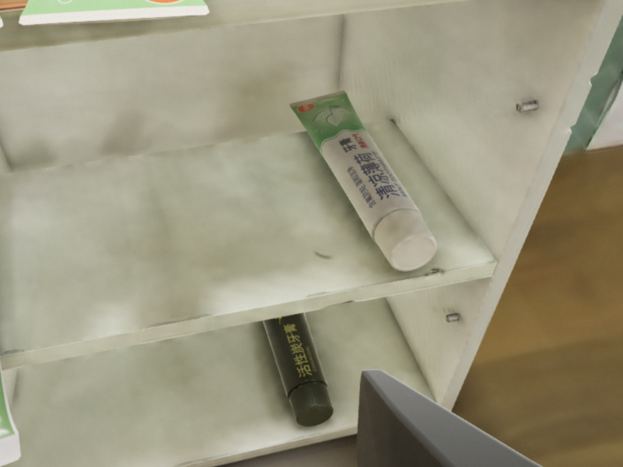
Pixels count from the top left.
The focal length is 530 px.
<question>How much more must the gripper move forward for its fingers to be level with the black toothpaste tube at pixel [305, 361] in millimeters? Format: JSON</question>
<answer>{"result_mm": 265}</answer>
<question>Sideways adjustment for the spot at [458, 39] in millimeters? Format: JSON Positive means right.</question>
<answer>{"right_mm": 119}</answer>
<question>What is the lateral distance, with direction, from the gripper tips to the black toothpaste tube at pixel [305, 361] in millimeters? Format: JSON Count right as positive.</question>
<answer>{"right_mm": 46}</answer>
